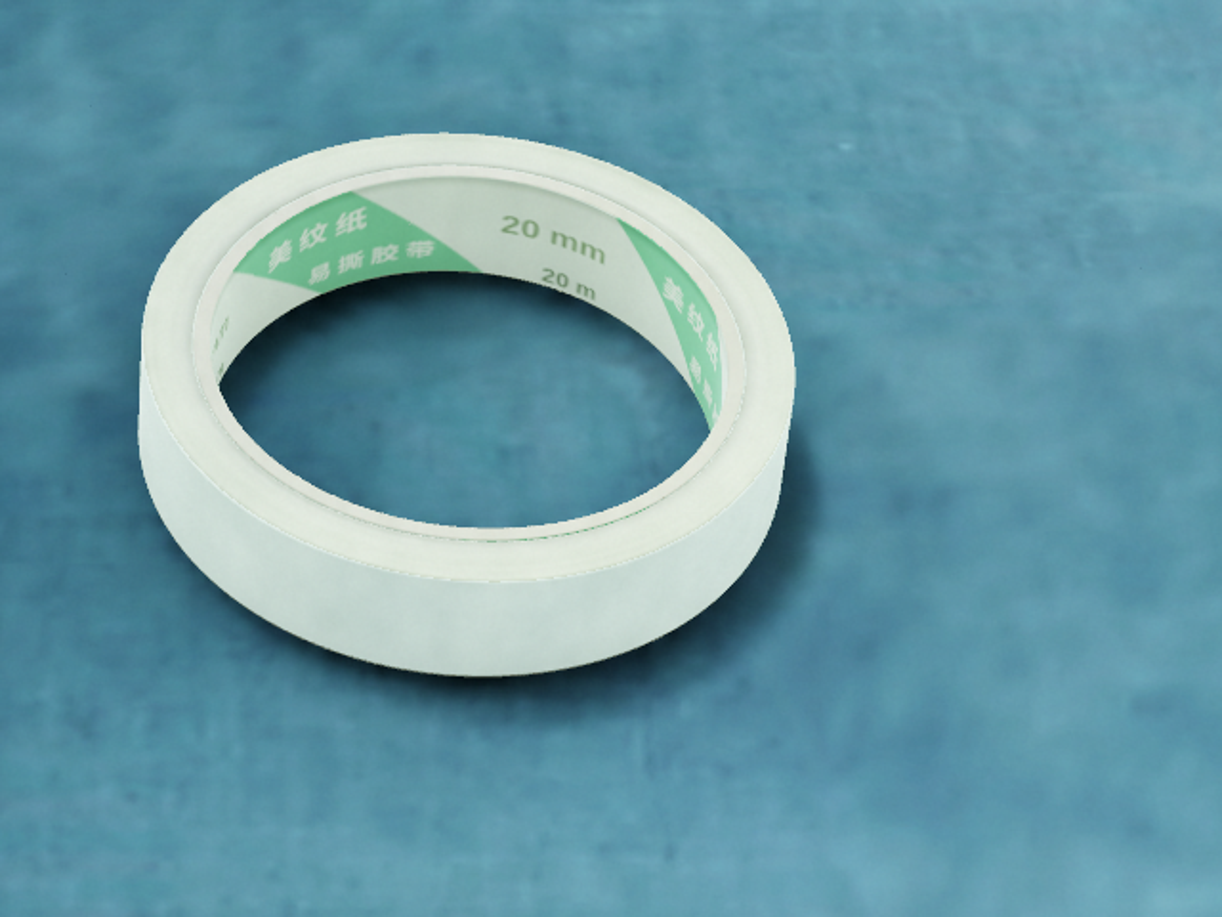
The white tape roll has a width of 96 mm.
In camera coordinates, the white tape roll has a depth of 849 mm.
